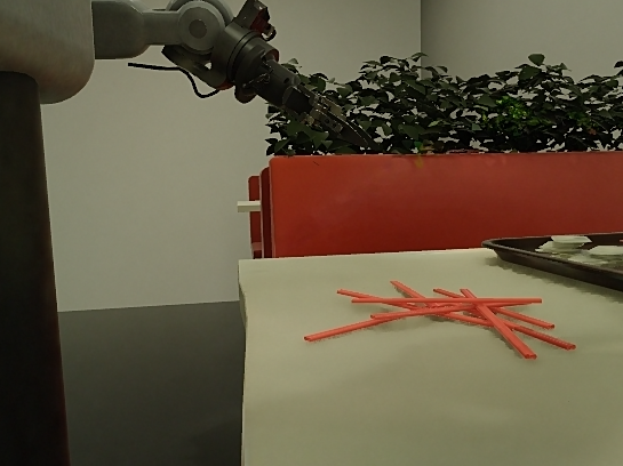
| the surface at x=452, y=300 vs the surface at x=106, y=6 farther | surface at x=106, y=6 |
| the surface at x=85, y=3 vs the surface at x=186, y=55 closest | surface at x=85, y=3 |
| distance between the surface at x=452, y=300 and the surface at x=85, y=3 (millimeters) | 344 |
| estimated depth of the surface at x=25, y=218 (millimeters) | 348 |
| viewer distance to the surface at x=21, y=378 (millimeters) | 344 |
